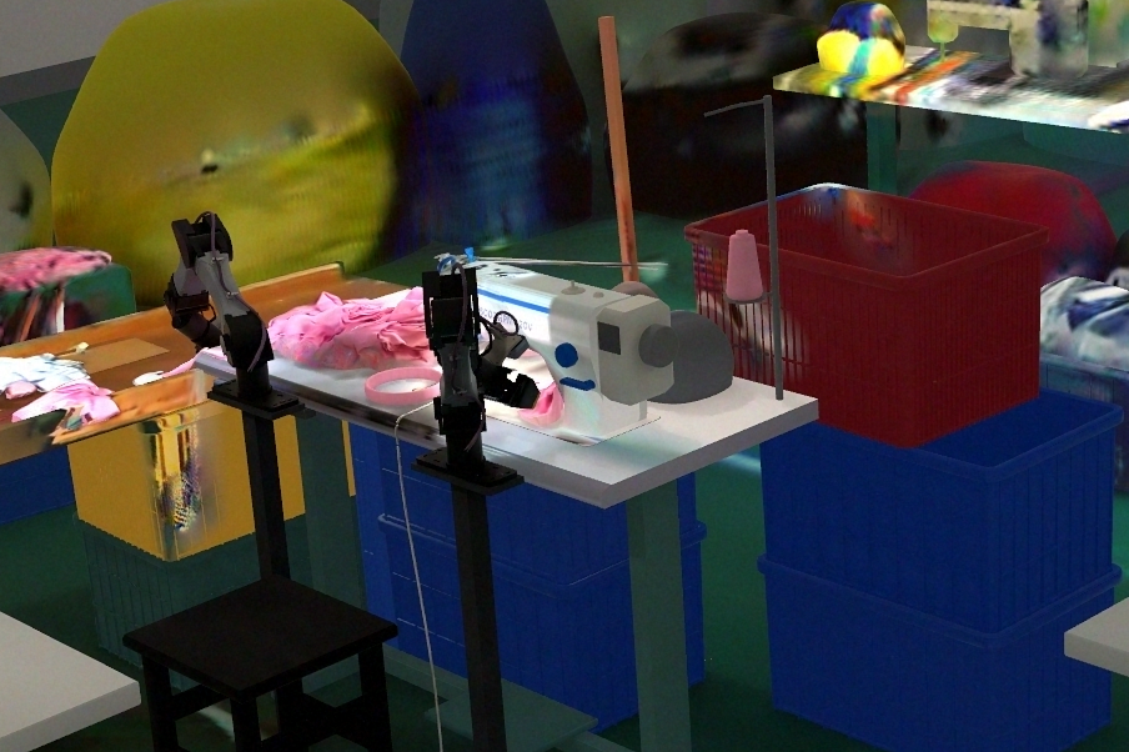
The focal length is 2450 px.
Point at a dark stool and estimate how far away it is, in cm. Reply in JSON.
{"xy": [289, 636], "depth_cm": 440.8}
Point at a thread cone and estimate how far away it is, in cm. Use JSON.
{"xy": [739, 261], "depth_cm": 437.5}
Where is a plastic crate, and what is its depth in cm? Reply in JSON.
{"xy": [1007, 522], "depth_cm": 443.8}
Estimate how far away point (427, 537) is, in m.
5.068
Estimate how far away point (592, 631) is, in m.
4.860
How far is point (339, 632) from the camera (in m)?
4.407
